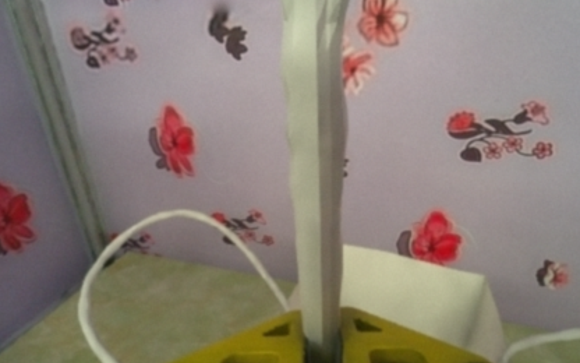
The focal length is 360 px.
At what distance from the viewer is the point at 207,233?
649mm

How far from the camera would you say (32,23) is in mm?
567

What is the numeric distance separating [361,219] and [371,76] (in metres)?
0.207

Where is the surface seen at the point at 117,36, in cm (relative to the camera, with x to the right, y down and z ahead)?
(-24.9, -21.3, 54.8)

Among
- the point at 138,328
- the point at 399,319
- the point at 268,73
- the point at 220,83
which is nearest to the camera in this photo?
the point at 399,319

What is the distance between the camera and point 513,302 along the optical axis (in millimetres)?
495

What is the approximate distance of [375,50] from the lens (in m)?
0.426

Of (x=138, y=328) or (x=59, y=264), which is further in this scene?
(x=59, y=264)

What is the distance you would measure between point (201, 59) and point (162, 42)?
0.064m

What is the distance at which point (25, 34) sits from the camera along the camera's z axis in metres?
0.557

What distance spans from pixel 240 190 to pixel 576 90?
459mm

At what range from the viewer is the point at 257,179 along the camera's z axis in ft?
1.852

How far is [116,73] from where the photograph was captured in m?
0.576

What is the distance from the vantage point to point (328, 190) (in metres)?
0.052

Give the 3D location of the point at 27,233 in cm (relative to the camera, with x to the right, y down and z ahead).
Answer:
(-42.2, 8.3, 63.0)

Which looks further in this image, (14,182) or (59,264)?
(59,264)

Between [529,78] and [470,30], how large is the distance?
0.279ft
